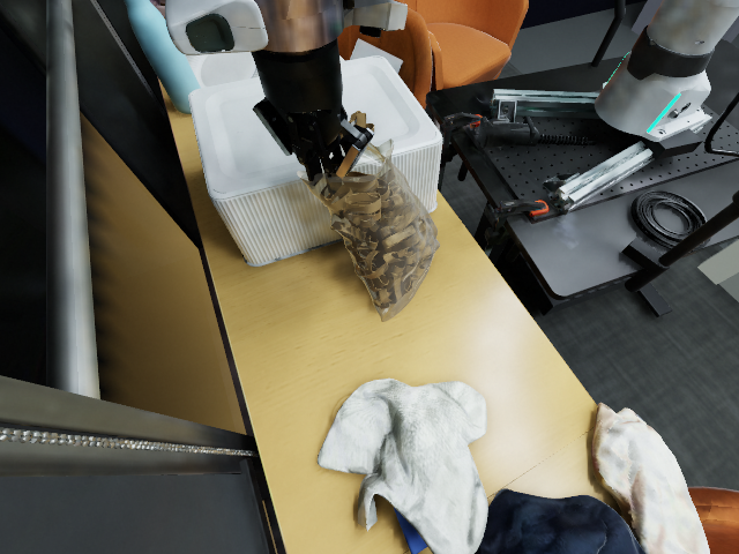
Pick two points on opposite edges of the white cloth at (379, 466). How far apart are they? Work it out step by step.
Actual size: about 19.7 cm
Edge pixels: (321, 466), (475, 466)
Size in pixels = 475 - 321 = 154 px
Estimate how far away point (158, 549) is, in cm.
27.0
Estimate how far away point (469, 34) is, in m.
1.56
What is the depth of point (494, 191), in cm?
67.4
